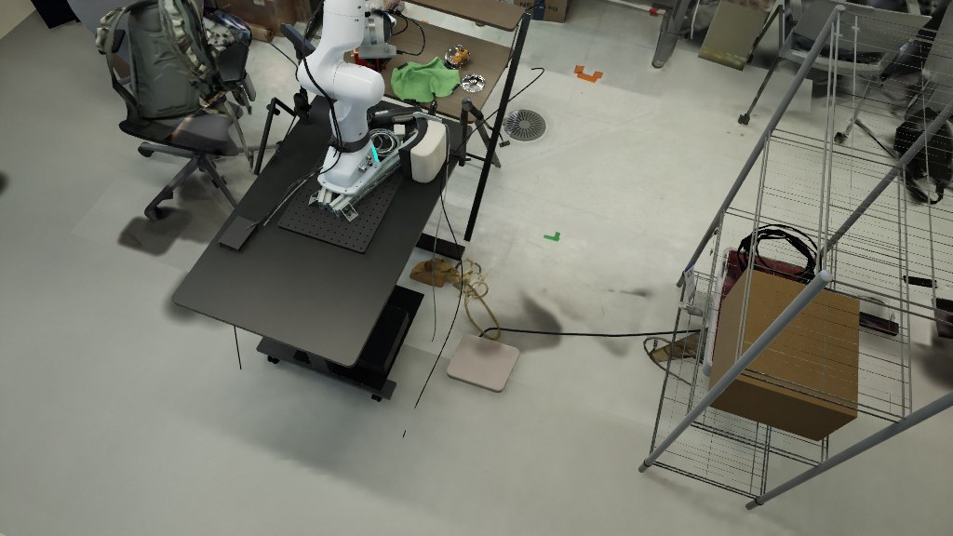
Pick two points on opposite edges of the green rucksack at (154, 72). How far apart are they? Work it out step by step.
Physical span ~ 40.8 cm
Opposite edges: (114, 89), (211, 50)
Span in the image = sqrt((211 - 114)**2 + (89 - 50)**2) = 105 px
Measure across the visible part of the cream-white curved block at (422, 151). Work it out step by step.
Physical span ~ 21.6 cm
Opposite edges: (412, 177), (437, 117)
Span in the image = sqrt((437 - 412)**2 + (177 - 117)**2) = 65 px
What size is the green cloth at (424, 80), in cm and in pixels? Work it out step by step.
Physical span ~ 26.4 cm
Opposite edges: (391, 86), (458, 74)
Span in the image = sqrt((458 - 391)**2 + (86 - 74)**2) = 68 px
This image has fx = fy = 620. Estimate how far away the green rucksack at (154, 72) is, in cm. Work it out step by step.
Depth = focal length * physical span / span in the image = 620 * 40.8 / 105 = 240.9 cm
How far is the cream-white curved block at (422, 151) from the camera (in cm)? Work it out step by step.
Depth = focal length * physical span / span in the image = 620 * 21.6 / 65 = 206.0 cm
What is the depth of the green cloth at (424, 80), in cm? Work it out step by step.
Depth = focal length * physical span / span in the image = 620 * 26.4 / 68 = 240.7 cm
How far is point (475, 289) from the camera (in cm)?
274.1
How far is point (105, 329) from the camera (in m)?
2.609
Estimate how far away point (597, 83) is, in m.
3.481
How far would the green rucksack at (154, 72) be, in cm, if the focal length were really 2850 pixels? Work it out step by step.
Depth = focal length * physical span / span in the image = 2850 * 40.8 / 105 = 1107.4 cm
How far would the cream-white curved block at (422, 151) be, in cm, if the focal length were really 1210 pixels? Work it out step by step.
Depth = focal length * physical span / span in the image = 1210 * 21.6 / 65 = 402.1 cm
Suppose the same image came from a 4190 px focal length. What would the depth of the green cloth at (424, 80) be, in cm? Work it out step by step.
Depth = focal length * physical span / span in the image = 4190 * 26.4 / 68 = 1626.7 cm
